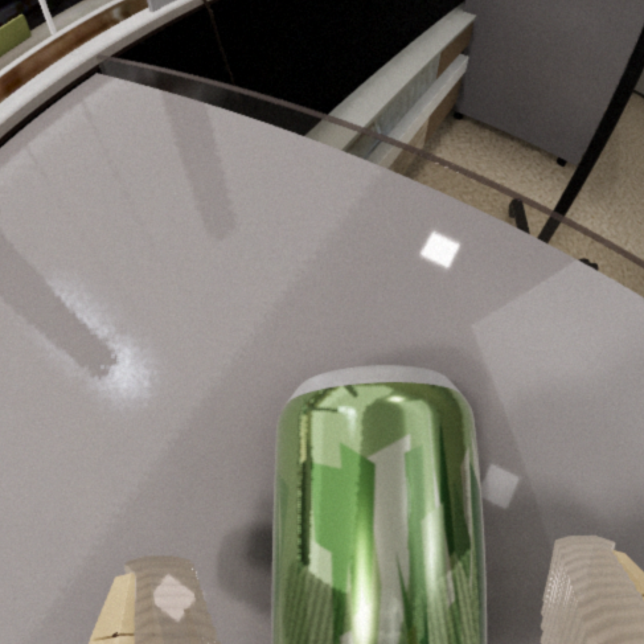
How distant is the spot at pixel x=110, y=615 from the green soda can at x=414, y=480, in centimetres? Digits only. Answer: 8.0
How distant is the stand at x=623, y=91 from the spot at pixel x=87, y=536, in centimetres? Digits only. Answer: 100.6
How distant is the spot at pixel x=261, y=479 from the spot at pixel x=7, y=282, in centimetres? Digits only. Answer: 19.2
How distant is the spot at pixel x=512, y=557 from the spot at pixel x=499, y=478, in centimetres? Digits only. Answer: 3.5
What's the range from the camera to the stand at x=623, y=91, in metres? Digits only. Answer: 0.602
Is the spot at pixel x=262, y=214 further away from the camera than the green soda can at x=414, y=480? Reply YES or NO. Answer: YES
